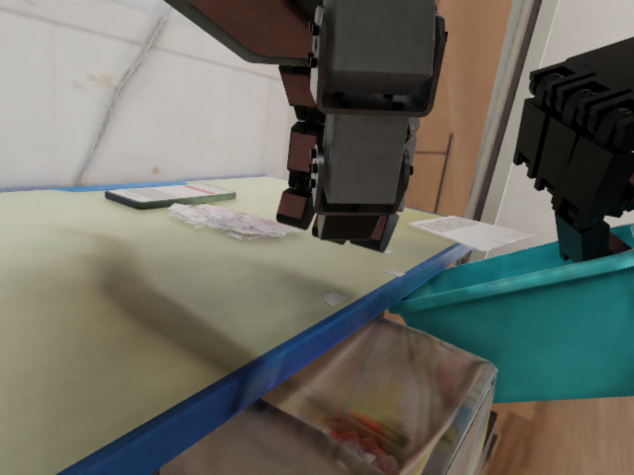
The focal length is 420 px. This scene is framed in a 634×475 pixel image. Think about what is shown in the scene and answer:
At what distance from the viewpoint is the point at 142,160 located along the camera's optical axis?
2.072 ft

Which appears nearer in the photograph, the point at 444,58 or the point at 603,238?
the point at 603,238

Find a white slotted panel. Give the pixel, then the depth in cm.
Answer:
[481,232], 59.4 cm

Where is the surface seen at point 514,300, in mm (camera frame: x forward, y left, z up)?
(325, -153, -49)

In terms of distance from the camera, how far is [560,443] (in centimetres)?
130.3

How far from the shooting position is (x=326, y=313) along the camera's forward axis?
28.8 cm

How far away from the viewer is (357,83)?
0.145m

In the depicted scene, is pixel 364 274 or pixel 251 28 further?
pixel 364 274

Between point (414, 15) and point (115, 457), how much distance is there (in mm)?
185

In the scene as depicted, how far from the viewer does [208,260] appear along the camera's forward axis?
35.8 cm

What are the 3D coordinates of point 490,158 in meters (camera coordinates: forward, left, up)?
(1.852, -0.765, 0.347)

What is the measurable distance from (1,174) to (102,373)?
41.6 centimetres

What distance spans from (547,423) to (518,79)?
136.4 centimetres

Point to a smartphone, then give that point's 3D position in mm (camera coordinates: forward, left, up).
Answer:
[188,195], at (553, 169, 55)

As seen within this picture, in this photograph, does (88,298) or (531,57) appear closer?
(88,298)

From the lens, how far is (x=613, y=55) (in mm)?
304

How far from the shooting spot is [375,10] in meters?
0.132

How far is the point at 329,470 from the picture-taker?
212mm

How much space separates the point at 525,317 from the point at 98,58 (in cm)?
57.5
